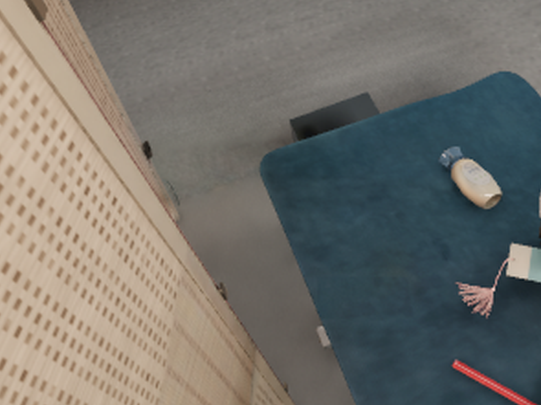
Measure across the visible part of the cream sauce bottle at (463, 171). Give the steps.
Physical size ≈ 15.5 cm
Edge pixels: (444, 152), (494, 203)
Apparent size = √((494 − 444)² + (203 − 152)²) = 71 px
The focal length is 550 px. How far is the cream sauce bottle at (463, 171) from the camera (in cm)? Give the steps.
Distance from the camera = focal length × physical size / apparent size = 550 × 15.5 / 71 = 120.1 cm
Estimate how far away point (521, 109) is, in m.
1.326
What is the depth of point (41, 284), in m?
0.546
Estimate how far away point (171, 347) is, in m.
0.832
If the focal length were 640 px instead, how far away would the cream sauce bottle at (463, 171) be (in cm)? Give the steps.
Distance from the camera = focal length × physical size / apparent size = 640 × 15.5 / 71 = 139.7 cm
